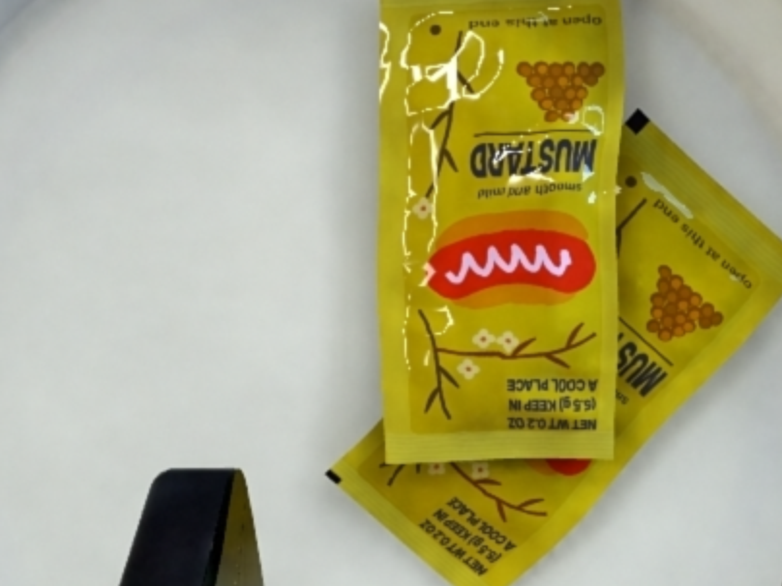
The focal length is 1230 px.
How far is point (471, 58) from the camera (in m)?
0.193
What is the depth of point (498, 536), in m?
0.209
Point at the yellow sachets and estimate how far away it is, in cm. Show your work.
Position in the image: (455, 97)
Opposite edges: (379, 212), (615, 214)
Apparent span = √((615 - 379)² + (214 - 212)²) = 236 px
True span ≈ 3.8 cm
Distance = focal length × true span / apparent span = 1230 × 3.8 / 236 = 19.8 cm
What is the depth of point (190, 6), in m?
0.199
